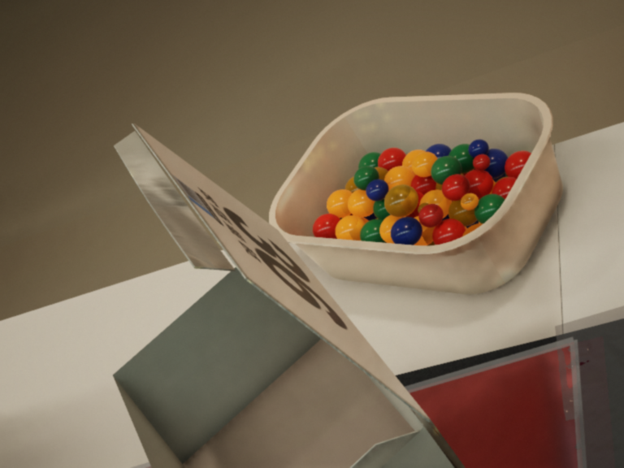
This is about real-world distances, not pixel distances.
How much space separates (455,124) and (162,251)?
165.1 cm

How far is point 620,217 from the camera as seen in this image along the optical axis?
1.918ft

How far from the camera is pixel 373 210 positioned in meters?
0.65

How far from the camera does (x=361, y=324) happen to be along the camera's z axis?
24.76 inches

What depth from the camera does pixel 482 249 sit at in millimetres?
569

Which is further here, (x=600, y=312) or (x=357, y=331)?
(x=600, y=312)

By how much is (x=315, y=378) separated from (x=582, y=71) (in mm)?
1667

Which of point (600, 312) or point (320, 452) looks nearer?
point (320, 452)

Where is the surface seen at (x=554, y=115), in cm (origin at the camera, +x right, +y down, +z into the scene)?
(42.4, -20.7, 192.2)

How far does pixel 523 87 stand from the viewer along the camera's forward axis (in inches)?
79.79

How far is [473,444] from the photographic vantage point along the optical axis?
52.1 cm

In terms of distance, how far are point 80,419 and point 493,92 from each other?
1.50 metres

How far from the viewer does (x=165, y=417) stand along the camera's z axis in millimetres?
404

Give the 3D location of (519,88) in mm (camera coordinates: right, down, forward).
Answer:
(384, -270, 2031)

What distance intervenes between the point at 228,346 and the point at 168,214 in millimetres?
126

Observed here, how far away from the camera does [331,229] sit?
0.66 m
